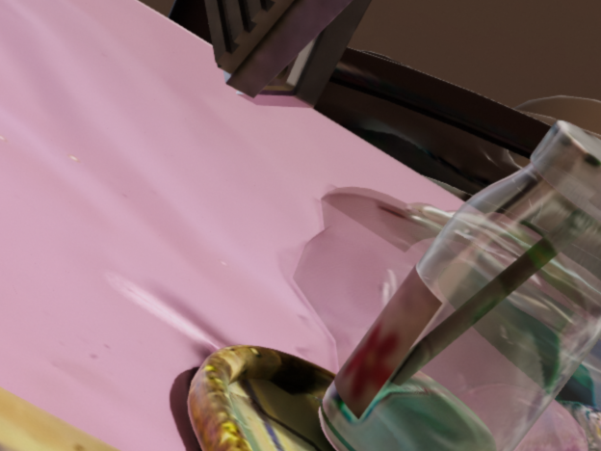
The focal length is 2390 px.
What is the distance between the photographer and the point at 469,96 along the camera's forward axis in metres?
1.173

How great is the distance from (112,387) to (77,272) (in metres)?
0.063

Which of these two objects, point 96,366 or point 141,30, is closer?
point 96,366

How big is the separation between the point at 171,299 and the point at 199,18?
19.47 inches

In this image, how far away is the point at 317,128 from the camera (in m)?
0.931

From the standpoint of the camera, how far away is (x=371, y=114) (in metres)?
1.218

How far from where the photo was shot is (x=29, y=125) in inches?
27.44

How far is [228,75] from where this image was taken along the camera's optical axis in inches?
13.19

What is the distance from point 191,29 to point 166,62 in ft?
0.804

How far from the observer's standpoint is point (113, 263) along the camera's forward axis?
633 mm

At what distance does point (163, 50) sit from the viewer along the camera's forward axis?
88.7 centimetres

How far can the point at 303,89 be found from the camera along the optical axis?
42.4 cm

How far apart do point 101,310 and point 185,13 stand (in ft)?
1.768

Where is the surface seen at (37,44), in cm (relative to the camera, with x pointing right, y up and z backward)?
(-8.6, 5.9, -78.3)

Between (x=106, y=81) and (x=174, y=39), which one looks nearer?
(x=106, y=81)

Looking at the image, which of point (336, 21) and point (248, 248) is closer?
point (336, 21)

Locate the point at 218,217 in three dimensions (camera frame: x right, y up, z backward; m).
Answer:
(-0.025, 0.003, -0.735)
